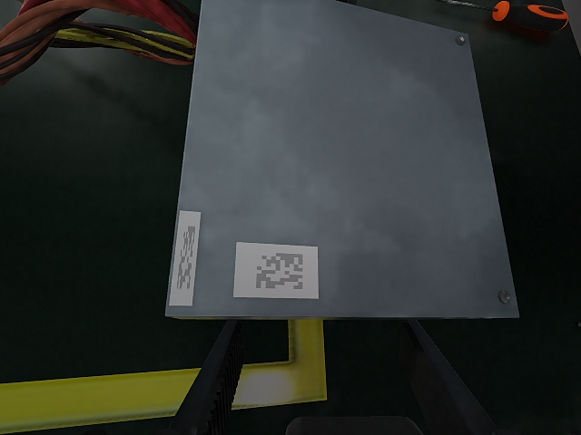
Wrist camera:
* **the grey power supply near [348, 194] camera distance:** 5.4 inches.
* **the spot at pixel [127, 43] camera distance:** 6.5 inches.
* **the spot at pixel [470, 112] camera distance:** 6.6 inches.
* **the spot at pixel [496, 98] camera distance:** 12.7 inches.
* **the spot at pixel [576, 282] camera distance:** 11.0 inches.
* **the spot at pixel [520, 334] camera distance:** 9.9 inches.
